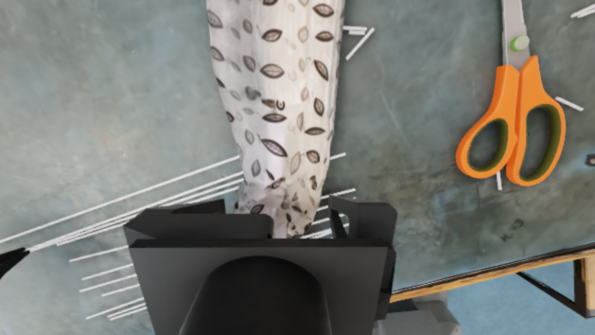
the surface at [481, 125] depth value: 0.193 m
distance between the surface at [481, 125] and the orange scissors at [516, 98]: 0.029 m
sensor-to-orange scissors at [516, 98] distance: 0.187 m
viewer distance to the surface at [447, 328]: 0.814 m
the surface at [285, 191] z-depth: 0.167 m
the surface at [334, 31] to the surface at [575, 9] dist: 0.179 m
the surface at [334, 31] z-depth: 0.175 m
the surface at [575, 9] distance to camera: 0.183 m
